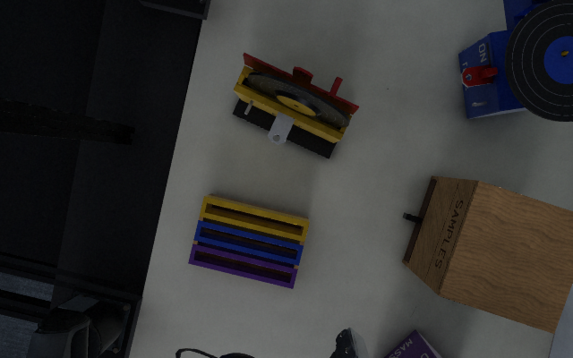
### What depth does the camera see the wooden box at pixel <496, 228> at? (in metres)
0.55m

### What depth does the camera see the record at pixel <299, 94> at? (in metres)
0.54m

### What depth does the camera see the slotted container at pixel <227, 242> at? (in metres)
0.68m

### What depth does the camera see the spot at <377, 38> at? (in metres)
0.72m

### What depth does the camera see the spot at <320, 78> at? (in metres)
0.73m

